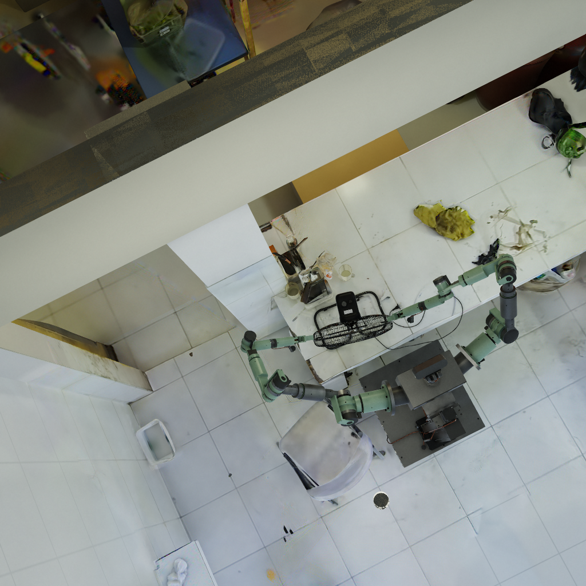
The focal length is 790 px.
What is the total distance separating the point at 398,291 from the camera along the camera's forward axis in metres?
4.248

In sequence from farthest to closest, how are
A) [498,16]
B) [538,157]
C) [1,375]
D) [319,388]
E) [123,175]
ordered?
1. [538,157]
2. [319,388]
3. [1,375]
4. [498,16]
5. [123,175]

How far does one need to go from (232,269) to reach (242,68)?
138.0 cm

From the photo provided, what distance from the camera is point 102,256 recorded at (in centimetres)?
268.1

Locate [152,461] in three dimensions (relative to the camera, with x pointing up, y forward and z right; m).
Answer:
(-1.059, 4.944, -0.882)

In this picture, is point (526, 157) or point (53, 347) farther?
point (526, 157)

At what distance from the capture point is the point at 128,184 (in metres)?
2.278

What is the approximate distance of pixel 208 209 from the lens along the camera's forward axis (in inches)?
107.39

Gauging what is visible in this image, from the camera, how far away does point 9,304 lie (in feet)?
8.811

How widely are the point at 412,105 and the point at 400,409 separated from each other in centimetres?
234.5

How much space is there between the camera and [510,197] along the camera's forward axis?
14.082 ft

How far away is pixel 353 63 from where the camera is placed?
2.231 meters

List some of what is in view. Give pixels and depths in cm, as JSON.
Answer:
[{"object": "black fan", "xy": [352, 317], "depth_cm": 390.2}, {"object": "white chair", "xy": [309, 441], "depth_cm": 457.8}, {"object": "white plastic container", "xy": [157, 433], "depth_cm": 511.6}, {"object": "yellow green rag", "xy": [443, 220], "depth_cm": 428.1}, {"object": "black sheet", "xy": [550, 113], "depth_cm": 429.1}]

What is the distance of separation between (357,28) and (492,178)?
2284 mm

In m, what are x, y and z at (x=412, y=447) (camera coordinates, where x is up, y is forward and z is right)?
(-0.897, 4.580, 0.694)

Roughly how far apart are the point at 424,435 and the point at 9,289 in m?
2.750

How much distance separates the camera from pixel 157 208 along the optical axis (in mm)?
2522

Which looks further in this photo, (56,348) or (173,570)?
(173,570)
